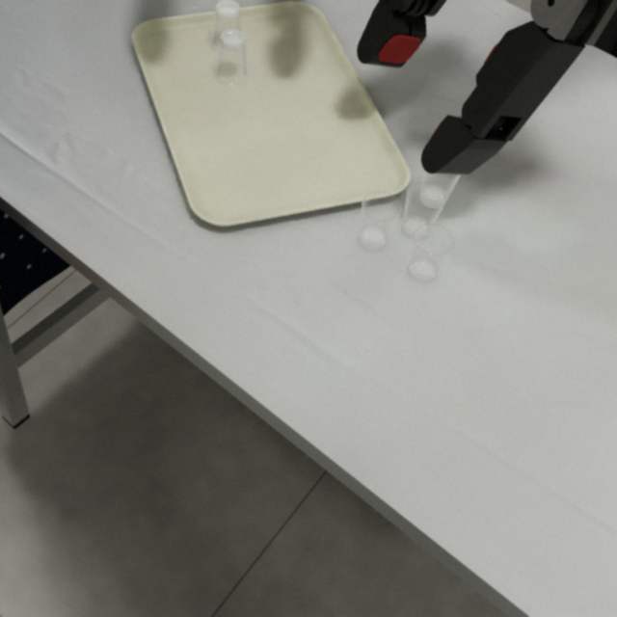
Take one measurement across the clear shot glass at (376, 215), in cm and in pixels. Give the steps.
Physical span ~ 5.0 cm
Edge pixels: (362, 245), (388, 192)
Span in pixels = sqrt((388 - 362)**2 + (245 - 192)**2) = 59 px
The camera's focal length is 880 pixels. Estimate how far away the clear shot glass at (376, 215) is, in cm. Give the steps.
Distance = focal length * physical span / span in pixels = 880 * 5.0 / 59 = 74.6 cm
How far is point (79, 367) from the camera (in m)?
1.524
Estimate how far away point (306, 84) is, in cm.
86.7
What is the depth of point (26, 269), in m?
1.319
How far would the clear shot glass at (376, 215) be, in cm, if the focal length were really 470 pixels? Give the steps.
Distance = focal length * physical span / span in pixels = 470 * 5.0 / 59 = 39.8 cm
